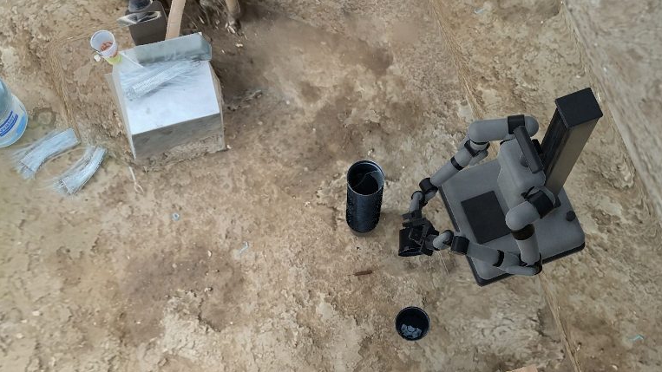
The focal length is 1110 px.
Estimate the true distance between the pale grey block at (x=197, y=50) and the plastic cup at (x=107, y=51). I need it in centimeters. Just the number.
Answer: 39
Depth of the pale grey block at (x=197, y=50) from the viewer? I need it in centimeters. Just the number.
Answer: 468
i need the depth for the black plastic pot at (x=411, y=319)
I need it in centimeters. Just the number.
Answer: 468
